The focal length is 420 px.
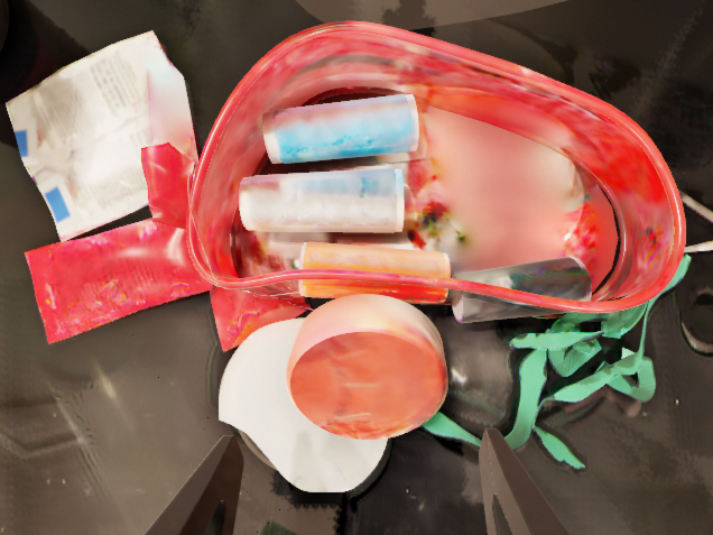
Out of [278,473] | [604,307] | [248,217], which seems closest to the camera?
[604,307]

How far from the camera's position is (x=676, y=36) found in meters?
0.171

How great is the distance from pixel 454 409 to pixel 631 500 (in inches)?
3.04

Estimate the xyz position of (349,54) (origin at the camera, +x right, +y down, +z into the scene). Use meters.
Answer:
(-0.002, -0.077, 0.152)

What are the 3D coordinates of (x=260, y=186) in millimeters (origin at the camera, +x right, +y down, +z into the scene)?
(-32, -27, 143)

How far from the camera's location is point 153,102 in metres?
0.175

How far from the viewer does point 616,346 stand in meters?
0.163

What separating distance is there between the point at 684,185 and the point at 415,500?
0.554 feet

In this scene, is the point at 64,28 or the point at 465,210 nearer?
the point at 465,210

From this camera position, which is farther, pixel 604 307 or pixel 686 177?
pixel 686 177

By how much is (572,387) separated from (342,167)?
0.124 m

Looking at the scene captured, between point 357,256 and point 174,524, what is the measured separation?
0.086 metres

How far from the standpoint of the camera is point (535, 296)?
12.7 centimetres

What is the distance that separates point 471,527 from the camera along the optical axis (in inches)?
6.32

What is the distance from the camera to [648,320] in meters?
0.163

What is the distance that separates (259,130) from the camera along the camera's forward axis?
15.7 cm

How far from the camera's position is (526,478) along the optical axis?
3.57 inches
